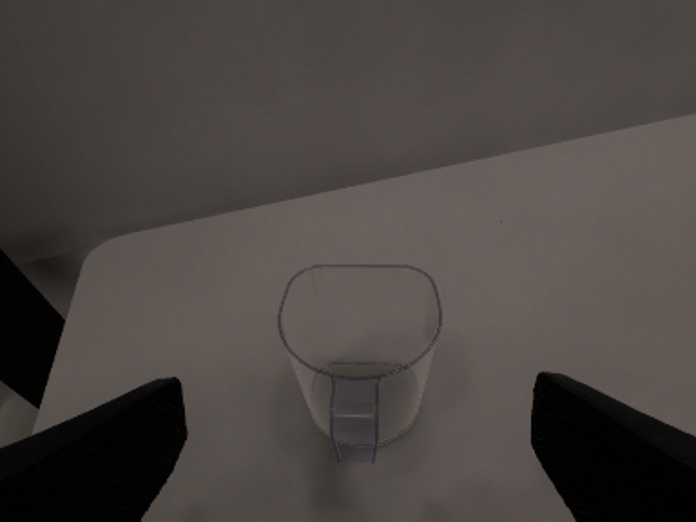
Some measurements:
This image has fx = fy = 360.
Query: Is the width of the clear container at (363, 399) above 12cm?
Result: No
